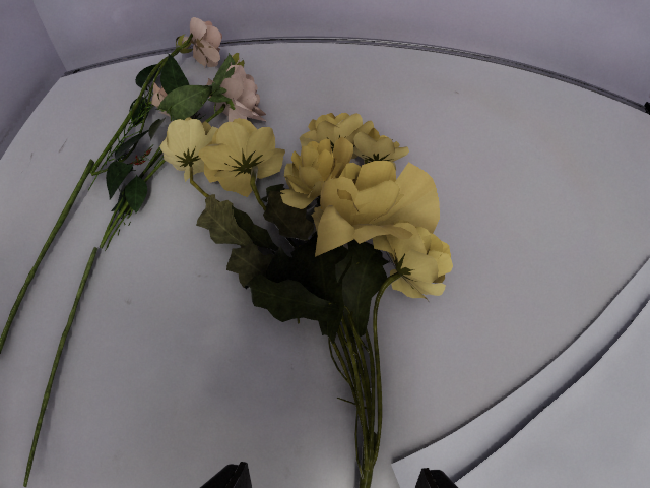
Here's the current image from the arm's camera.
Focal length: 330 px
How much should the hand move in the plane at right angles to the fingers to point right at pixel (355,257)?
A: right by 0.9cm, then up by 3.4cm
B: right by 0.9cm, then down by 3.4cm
A
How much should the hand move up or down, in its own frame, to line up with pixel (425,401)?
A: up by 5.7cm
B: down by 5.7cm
B
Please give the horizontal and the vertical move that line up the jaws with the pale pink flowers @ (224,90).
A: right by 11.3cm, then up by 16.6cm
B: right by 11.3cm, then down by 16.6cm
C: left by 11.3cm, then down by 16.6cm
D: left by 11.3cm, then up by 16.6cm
D
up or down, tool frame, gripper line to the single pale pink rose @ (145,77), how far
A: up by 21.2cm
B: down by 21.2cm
A
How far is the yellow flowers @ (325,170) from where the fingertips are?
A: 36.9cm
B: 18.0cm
B
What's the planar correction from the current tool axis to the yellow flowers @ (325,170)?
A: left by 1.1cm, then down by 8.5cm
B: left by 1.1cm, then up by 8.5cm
B
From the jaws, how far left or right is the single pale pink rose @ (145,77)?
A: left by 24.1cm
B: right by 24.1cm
A
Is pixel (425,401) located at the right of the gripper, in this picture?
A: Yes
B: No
A
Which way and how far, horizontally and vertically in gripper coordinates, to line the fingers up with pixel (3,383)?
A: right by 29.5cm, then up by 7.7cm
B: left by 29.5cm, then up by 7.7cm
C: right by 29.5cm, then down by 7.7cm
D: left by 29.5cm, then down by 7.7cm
D
